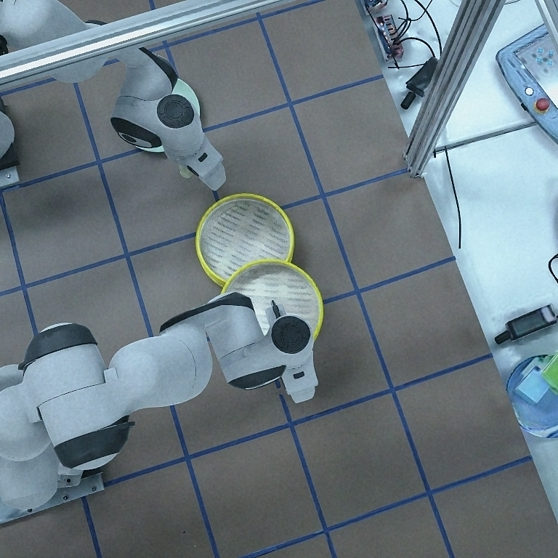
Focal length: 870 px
- 3D distance between the blue block located at (532,388) and the black adapter located at (536,317): 0.19m
- 3D distance between the spot at (59,276) and the spot at (65,78): 0.60m
- 3D distance between the spot at (513,41) and the spot at (309,448): 1.16m
- 3D distance between the spot at (259,486) and the spot at (515,99): 1.15m
- the blue block located at (532,388) depth from viewpoint: 1.92m
